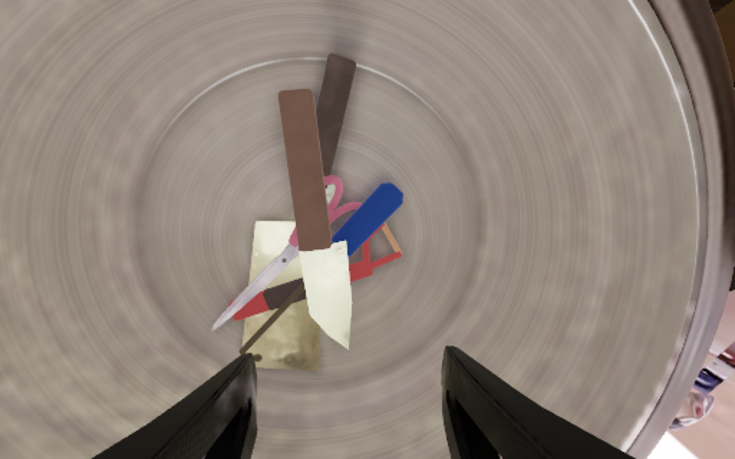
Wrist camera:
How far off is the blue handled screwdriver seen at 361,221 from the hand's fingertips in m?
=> 0.185
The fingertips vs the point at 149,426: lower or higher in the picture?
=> higher
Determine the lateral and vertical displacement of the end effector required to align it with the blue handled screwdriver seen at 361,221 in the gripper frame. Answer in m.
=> right: 0.012 and down: 0.013
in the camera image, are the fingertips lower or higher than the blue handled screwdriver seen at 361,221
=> lower
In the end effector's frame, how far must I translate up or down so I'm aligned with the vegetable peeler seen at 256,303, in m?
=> down: 0.094
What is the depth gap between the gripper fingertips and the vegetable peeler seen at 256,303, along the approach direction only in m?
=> 0.184
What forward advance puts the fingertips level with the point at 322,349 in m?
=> 0.200
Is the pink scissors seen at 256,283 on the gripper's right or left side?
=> left
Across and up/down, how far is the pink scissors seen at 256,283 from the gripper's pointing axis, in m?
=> left: 0.087 and down: 0.071
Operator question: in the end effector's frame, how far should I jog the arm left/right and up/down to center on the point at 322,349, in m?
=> left: 0.031 and down: 0.167
